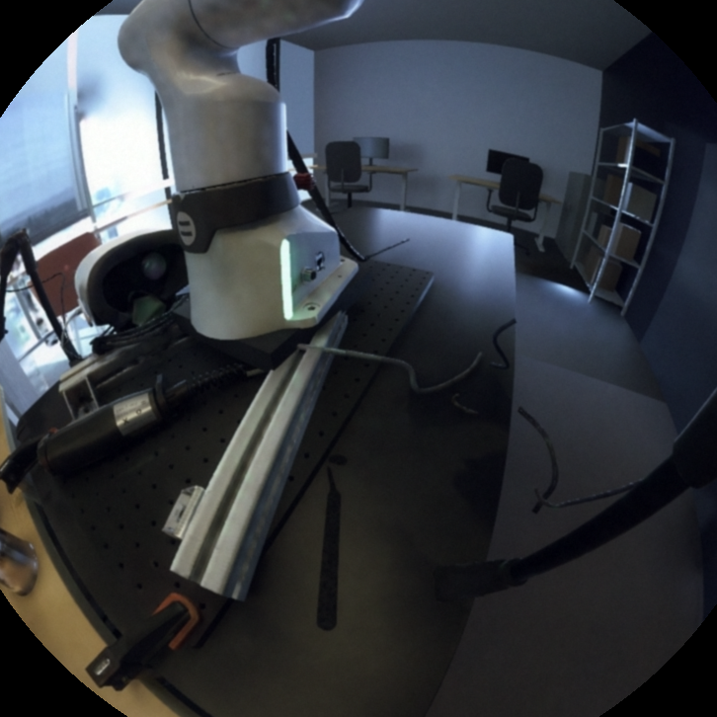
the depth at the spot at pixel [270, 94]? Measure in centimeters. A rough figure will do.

Estimated at 17 centimetres.

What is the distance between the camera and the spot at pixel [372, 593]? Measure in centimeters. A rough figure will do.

It's about 16 centimetres away.

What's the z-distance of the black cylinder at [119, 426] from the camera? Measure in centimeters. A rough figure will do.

That's 21 centimetres.

